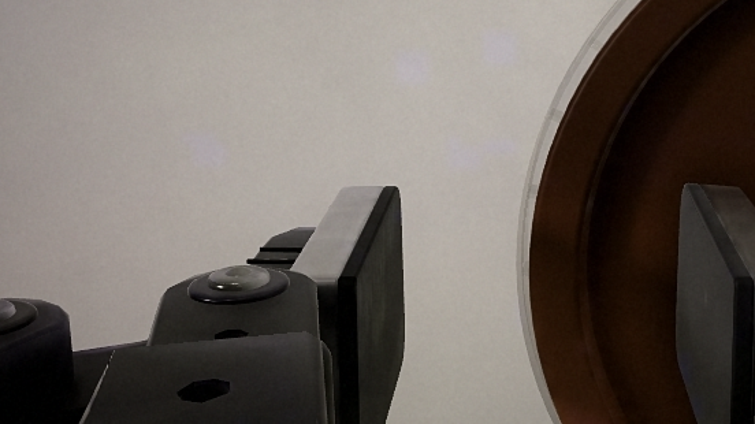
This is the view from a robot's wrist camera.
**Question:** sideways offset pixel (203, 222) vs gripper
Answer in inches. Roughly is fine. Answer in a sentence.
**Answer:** The left/right displacement of pixel (203, 222) relative to the tool tip is 3 inches to the left.

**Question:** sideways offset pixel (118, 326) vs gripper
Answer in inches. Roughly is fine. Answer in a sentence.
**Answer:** The left/right displacement of pixel (118, 326) relative to the tool tip is 4 inches to the left.

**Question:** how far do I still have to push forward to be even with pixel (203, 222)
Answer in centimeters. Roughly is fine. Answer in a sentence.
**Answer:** Moving straight along its axis, the tool tip reaches the level of pixel (203, 222) after 15 centimeters.

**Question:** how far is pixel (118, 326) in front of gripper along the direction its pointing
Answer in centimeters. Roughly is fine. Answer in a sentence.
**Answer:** Projected onto the approach axis, the distance from the fingertips to pixel (118, 326) comes to 15 centimeters.

